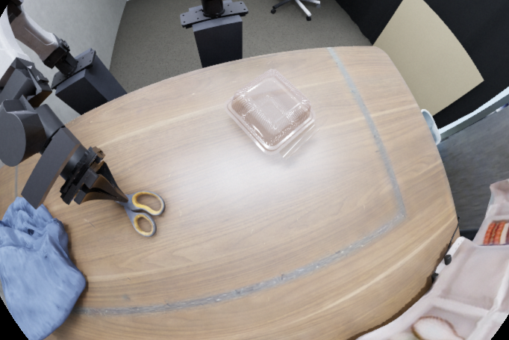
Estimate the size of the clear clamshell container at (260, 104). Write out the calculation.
Actual size ~ 14.1 cm
Opposite edges: (246, 83), (303, 144)
Size in the image = sqrt((303 - 246)**2 + (144 - 83)**2) = 83 px
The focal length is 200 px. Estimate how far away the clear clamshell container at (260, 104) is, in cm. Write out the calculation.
Distance = focal length * actual size / size in the image = 200 * 14.1 / 83 = 34.0 cm
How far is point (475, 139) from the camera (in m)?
0.912
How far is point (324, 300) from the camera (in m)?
0.306
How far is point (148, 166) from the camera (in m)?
0.355
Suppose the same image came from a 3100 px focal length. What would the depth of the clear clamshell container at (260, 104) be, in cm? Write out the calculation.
Distance = focal length * actual size / size in the image = 3100 * 14.1 / 83 = 526.6 cm
